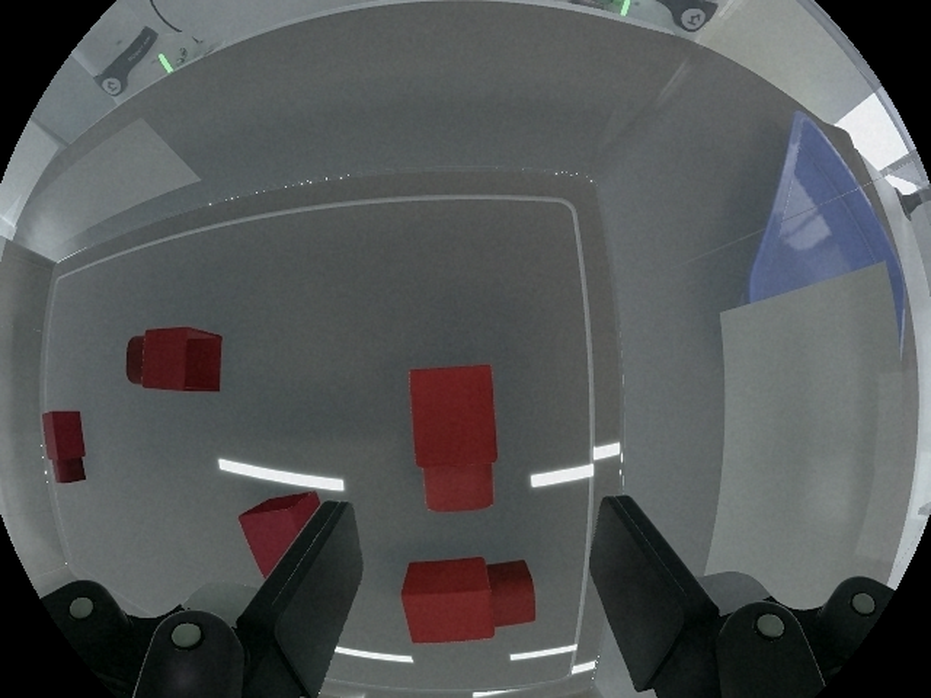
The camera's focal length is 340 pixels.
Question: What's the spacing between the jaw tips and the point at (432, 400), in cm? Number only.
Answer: 6.3

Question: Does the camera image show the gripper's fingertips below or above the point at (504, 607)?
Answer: above

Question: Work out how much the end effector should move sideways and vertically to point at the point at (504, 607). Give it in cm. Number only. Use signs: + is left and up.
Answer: (-1.5, -7.6)

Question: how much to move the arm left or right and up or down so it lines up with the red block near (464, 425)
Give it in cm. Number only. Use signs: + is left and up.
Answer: (+0.2, +0.6)

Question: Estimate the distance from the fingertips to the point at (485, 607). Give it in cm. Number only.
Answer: 8.5

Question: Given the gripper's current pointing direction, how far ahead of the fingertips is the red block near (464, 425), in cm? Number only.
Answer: 5.8

